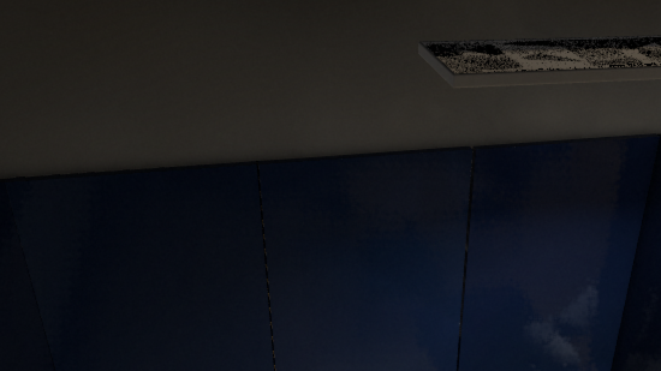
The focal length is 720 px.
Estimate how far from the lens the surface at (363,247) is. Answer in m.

approximately 1.53 metres

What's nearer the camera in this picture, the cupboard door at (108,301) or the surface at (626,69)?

the surface at (626,69)

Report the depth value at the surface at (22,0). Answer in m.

approximately 1.26 metres

